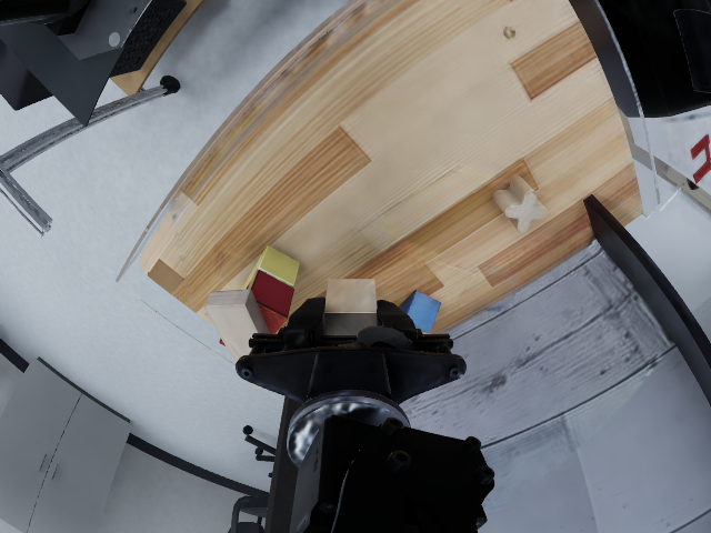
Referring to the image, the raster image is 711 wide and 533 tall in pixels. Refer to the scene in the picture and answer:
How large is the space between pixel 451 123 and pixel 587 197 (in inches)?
5.03

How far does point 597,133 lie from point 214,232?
296 mm

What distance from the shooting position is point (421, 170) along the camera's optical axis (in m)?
0.20

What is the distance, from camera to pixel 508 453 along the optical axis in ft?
0.59

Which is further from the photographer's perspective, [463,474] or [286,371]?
[286,371]

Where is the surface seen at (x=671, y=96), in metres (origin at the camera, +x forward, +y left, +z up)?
(0.222, -0.381, 0.206)

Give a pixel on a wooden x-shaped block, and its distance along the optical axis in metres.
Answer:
[514, 203], 0.192 metres

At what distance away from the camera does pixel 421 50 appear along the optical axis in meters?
0.16

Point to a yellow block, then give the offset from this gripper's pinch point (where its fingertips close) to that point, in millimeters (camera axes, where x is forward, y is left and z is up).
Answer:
[272, 258], offset (38, 58, 35)

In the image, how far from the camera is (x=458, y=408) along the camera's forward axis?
0.768 feet

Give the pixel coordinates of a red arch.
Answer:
[266,289]

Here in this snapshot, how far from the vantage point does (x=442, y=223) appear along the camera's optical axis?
228 millimetres

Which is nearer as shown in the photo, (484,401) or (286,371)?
(286,371)

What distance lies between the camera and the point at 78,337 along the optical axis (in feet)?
4.14

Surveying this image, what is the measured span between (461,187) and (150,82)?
80.0 centimetres

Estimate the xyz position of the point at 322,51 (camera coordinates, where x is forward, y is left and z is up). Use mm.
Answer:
(159, 19, 123)

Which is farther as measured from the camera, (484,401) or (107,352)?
(107,352)

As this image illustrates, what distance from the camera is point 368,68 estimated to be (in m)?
0.17

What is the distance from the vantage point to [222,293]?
189 millimetres

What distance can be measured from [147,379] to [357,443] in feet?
6.02
